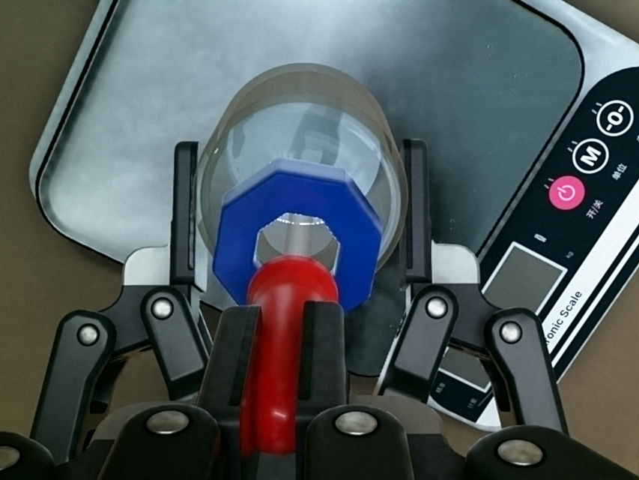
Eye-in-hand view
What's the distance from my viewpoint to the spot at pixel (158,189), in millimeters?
The spot at pixel (158,189) sits about 299 mm away.
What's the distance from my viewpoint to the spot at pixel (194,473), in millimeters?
The spot at pixel (194,473) sits about 99 mm away.
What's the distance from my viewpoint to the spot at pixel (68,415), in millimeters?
The spot at pixel (68,415) sits about 225 mm away.
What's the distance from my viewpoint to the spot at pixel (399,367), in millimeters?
The spot at pixel (399,367) sits about 226 mm away.
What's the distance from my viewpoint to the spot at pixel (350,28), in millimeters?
The spot at pixel (350,28) sits about 281 mm away.
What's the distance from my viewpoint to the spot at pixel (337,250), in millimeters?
The spot at pixel (337,250) sits about 198 mm away.
